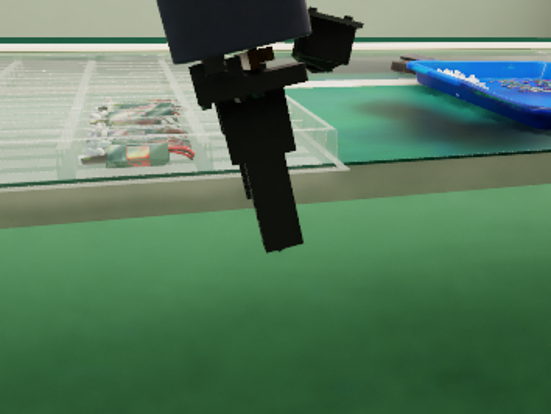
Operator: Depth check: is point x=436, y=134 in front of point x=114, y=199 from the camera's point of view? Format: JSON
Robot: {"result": false}
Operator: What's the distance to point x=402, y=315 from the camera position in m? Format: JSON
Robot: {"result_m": 1.62}
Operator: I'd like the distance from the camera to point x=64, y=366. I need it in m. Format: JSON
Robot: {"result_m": 1.38}
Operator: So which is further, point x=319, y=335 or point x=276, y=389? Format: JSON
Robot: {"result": "point x=319, y=335"}
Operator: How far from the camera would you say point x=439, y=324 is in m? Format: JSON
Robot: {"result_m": 1.57}
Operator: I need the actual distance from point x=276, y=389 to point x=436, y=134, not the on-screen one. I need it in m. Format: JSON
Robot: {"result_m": 0.93}
